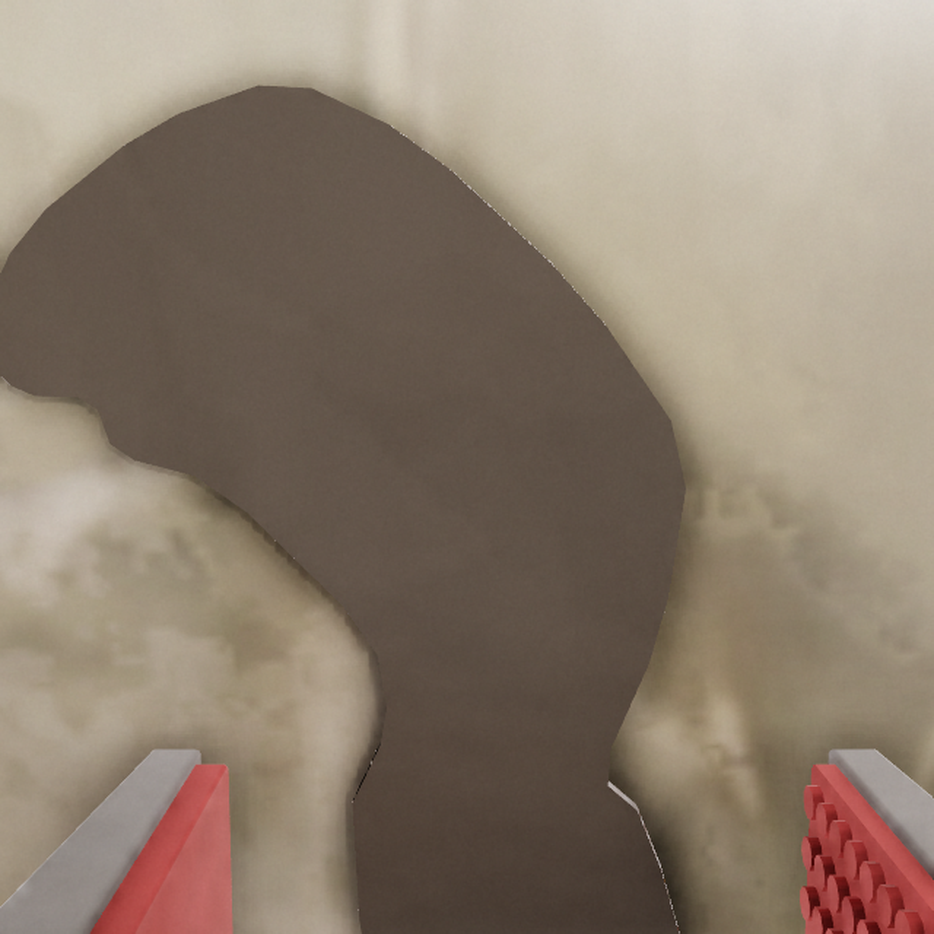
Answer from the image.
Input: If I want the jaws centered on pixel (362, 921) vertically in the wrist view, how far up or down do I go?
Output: Down: 13 millimetres.
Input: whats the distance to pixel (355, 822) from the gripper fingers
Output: About 19 millimetres.
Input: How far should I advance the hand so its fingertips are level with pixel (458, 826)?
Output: About 8 millimetres.
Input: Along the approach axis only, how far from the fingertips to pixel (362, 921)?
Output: About 10 millimetres.
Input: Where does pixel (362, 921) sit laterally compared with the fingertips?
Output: Left: 16 millimetres.
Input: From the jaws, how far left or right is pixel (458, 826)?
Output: Left: 6 millimetres.
